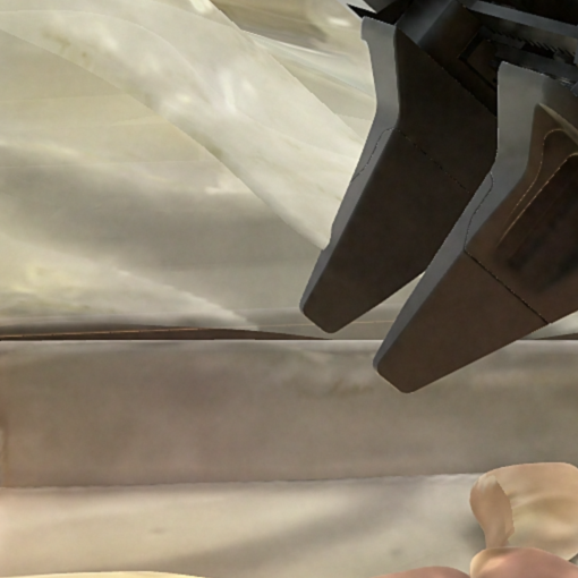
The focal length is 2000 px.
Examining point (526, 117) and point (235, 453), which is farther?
point (235, 453)

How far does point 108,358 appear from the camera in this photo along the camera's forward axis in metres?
0.557

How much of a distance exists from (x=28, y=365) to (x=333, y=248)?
11.1 cm

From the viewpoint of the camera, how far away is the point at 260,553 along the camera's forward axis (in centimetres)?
50.2

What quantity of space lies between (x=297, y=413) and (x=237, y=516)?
1.51 inches

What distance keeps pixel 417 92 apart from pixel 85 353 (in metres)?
0.127

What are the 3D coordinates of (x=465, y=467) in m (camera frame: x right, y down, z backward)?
(0.048, 0.049, -0.545)

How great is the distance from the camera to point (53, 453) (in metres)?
0.559

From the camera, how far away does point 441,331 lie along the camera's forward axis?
443 mm

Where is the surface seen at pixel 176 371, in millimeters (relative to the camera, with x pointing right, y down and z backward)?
(-31, 23, -554)

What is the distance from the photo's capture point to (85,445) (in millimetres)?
558

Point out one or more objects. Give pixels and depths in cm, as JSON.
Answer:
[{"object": "wonton", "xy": [563, 507], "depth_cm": 48.0}]

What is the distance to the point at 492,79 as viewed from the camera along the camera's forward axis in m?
0.503

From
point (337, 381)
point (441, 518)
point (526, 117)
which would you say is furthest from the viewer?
point (337, 381)

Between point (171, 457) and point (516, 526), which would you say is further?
point (171, 457)

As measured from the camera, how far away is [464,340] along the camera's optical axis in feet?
1.459

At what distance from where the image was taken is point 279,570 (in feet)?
1.610
